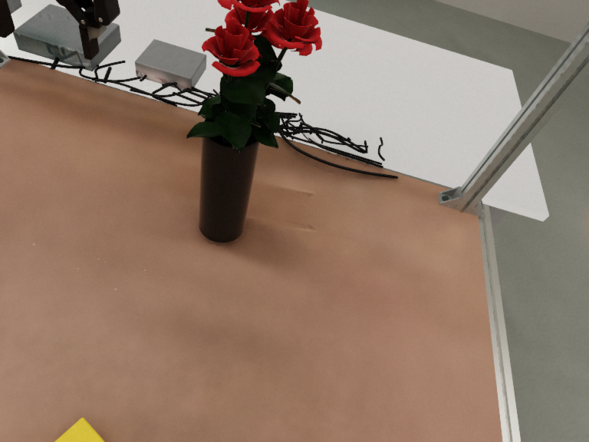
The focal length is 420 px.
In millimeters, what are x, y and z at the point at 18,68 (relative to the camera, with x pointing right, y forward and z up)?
(-649, 981, 357)

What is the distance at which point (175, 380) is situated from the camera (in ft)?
2.088

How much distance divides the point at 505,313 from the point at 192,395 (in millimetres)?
1548

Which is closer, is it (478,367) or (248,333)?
(248,333)

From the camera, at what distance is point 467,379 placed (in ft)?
2.413

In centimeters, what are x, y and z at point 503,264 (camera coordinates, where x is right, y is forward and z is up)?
(96.5, 192.9, -20.0)

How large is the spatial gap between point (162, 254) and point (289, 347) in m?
0.284

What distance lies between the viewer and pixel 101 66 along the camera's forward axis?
41.23 inches

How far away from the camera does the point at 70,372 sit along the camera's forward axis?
61.5 centimetres

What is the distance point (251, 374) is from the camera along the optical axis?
0.666 meters

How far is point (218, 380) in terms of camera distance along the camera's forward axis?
0.650 m

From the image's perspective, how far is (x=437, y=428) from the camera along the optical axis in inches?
26.51

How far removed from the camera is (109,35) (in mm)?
1071

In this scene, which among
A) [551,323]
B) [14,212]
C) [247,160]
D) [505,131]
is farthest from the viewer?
[551,323]

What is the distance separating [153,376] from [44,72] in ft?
2.575

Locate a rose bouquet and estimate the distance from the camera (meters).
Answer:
(244, 80), 0.520 meters

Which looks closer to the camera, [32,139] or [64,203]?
[64,203]

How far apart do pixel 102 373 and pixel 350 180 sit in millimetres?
636
